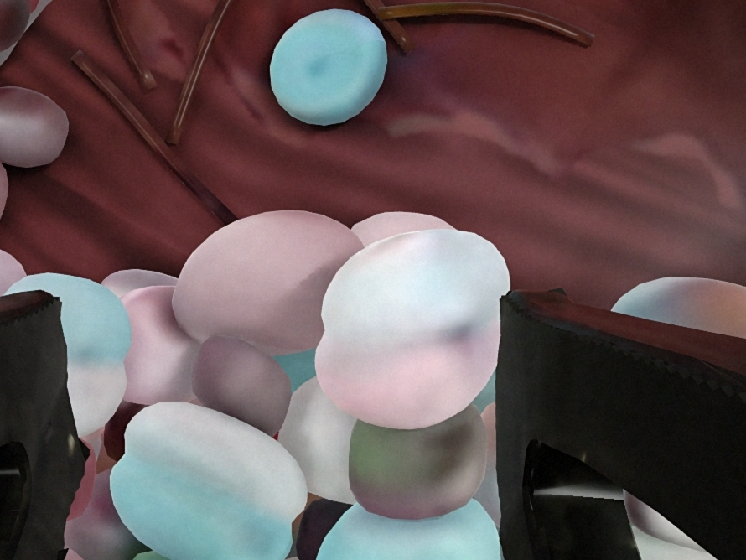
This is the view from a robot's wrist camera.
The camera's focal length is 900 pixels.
**Camera distance of the thin brown strand @ column 506, row 8?
Options: 3.3 cm | 6.1 cm | 21.9 cm | 11.6 cm**
21.9 cm

**If I wanted my jaws lined up with the thin brown strand @ column 506, row 8, how far would I slide sideways?
Options: left 4.9 cm | right 4.9 cm**
right 4.9 cm

**sideways offset the blue marshmallow @ column 349, row 64 vs gripper
Measure in centimeters.**
right 1.1 cm

**Please report the distance between the lens and the blue marshmallow @ column 349, row 64.
Options: 54.5 cm | 33.6 cm | 20.7 cm**
20.7 cm

**Is the pointing axis of your fingers within 4 cm of point column 29, row 1?
Options: Yes | No**
No

**How far is point column 484, row 455 laterally from where the fingertips are?
Options: right 2.6 cm | left 2.6 cm**
right 2.6 cm

**Tell me how far the end effector's fingertips are from point column 311, row 545.
Options: 18.0 cm | 3.9 cm | 8.4 cm | 1.8 cm**
8.4 cm

